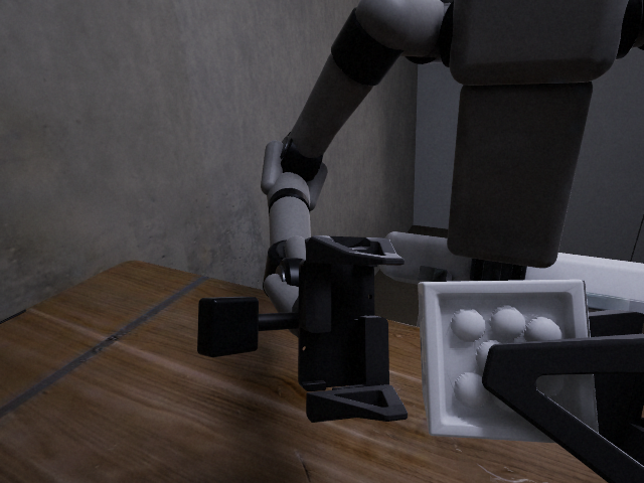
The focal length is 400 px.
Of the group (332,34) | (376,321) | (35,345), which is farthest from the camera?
(332,34)

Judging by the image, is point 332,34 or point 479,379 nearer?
point 479,379

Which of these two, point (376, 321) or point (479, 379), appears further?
point (376, 321)

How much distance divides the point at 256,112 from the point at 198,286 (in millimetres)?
690

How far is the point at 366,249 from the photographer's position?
0.977ft

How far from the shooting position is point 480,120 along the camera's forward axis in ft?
1.911

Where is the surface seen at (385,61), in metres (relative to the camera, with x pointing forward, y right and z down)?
(0.535, 0.086, -0.243)

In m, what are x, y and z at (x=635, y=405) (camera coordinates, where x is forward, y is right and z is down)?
(0.174, 0.138, 0.072)

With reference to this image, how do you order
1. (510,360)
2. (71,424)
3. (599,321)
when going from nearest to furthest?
(510,360)
(599,321)
(71,424)

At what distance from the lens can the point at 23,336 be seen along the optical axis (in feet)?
2.067

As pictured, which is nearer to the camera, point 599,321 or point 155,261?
point 599,321

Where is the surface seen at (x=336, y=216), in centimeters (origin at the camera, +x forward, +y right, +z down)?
(189.2, 7.0, -11.8)

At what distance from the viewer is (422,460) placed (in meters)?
0.400

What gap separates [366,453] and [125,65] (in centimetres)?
85.2

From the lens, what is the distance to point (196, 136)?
3.376 feet

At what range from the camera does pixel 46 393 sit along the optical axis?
511 mm

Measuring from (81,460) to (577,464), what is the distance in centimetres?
50.6

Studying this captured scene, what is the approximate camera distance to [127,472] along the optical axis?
40.3 centimetres

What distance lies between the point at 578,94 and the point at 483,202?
0.615 feet

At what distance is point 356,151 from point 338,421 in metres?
1.708

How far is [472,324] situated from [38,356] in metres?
0.661

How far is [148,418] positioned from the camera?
46.7cm

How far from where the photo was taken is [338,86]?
57.1 centimetres
